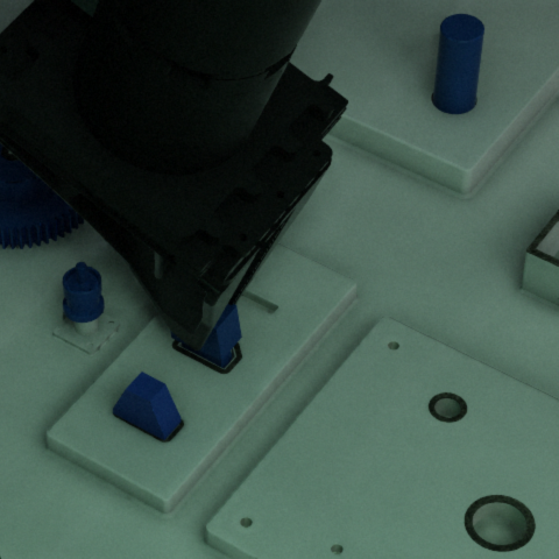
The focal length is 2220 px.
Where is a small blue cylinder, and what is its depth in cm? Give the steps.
Pixel: (453, 80)
Opposite edges: (452, 113), (464, 14)
Size in the image = √((464 − 452)² + (113 − 14)²) = 100 px
Actual size ≈ 3.9 cm
Distance = focal length × actual size / size in the image = 2220 × 3.9 / 100 = 86.6 cm
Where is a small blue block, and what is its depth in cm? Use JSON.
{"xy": [157, 408], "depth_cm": 72.6}
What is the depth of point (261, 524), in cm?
70.7
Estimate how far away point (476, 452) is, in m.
0.724
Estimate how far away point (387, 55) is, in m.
0.849
